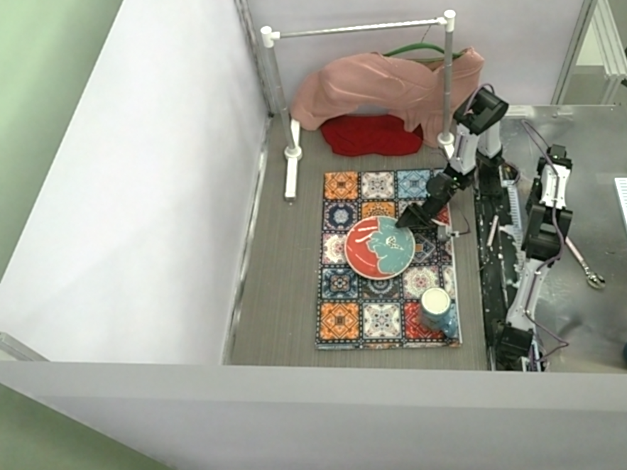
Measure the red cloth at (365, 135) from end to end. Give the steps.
Physical span ≈ 35.0 cm
Opposite edges: (323, 136), (423, 134)
Apparent span = √((423 − 323)² + (136 − 134)²) = 100 px
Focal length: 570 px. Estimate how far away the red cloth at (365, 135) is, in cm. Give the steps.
Depth = focal length × physical span ÷ apparent span = 570 × 35.0 ÷ 100 = 199.5 cm
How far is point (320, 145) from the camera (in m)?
2.011
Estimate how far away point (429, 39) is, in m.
1.851
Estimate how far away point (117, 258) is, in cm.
101.0
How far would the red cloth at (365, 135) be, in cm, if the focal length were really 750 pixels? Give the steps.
Depth = focal length × physical span ÷ apparent span = 750 × 35.0 ÷ 100 = 262.5 cm
